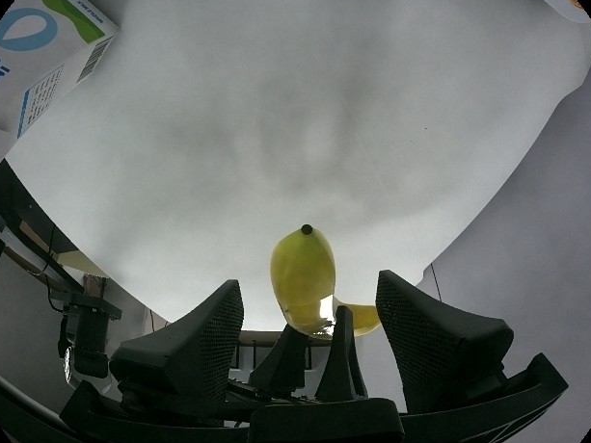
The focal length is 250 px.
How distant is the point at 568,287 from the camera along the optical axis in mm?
122

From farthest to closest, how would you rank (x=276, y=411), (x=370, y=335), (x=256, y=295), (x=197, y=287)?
(x=370, y=335) > (x=256, y=295) > (x=197, y=287) > (x=276, y=411)

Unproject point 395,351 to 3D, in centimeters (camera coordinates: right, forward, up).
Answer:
(4.4, 9.2, -5.7)

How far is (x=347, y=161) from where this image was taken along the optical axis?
0.614 feet

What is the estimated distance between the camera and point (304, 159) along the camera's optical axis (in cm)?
18.5

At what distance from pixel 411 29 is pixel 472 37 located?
0.150 feet

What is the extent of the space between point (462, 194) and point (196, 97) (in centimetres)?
25.7

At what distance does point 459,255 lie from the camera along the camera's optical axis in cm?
31.0

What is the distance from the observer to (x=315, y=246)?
9.0 cm

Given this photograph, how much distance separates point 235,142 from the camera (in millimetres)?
169

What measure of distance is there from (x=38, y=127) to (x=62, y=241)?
0.473 m

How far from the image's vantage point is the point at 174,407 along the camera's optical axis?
0.045 meters

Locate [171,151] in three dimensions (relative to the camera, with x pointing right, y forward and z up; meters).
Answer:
(-0.097, 0.171, 0.055)

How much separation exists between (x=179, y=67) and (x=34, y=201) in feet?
1.756

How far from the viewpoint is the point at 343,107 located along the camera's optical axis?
5.87 inches

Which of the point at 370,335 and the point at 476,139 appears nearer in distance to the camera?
the point at 476,139

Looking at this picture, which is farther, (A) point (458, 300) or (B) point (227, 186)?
(A) point (458, 300)

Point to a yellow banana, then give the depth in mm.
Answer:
[295, 264], 93 mm
